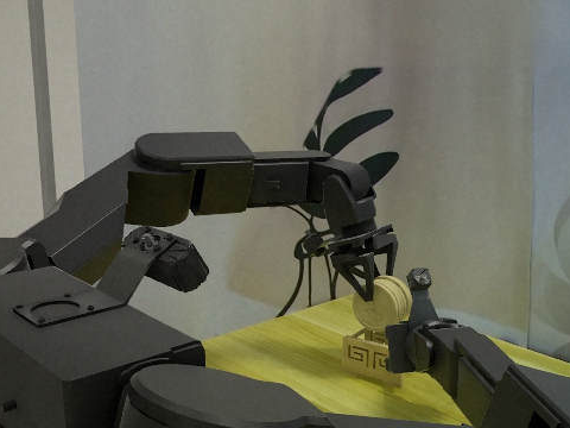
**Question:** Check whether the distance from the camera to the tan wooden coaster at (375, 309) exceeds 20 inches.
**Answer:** yes

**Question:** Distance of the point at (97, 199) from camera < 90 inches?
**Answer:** yes

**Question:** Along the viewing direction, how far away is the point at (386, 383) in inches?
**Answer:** 46.4

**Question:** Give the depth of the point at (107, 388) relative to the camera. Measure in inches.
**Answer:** 21.1

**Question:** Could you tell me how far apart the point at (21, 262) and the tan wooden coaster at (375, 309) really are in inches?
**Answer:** 22.7

